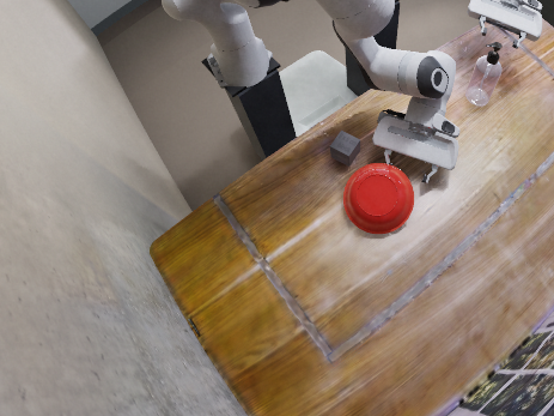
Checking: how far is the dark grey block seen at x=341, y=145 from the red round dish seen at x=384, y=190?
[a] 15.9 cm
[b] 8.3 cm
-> a
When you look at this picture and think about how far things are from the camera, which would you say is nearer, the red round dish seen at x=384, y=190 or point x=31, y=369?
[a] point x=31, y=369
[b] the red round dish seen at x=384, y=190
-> a
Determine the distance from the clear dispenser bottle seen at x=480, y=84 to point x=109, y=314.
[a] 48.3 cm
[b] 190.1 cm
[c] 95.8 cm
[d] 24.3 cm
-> c
